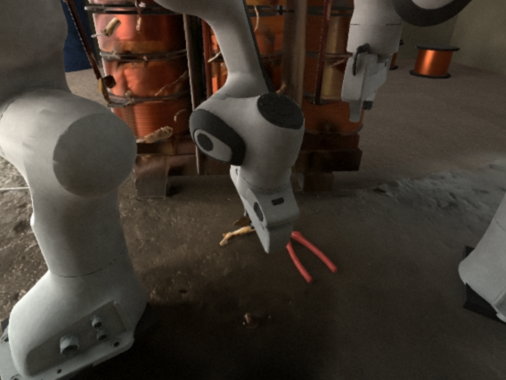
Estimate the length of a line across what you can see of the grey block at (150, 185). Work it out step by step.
Real span ≈ 9.5 cm
Edges: (135, 186), (170, 185)
Apparent span = √((170 − 135)² + (186 − 185)²) = 35 px
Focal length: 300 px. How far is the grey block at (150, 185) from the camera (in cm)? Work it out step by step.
Distance = focal length × real span / apparent span = 300 × 9.5 / 35 = 81.4 cm
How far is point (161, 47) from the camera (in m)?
0.725
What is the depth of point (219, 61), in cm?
75.2
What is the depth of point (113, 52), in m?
0.682
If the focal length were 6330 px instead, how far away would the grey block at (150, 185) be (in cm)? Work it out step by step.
Distance = focal length × real span / apparent span = 6330 × 9.5 / 35 = 1718.1 cm
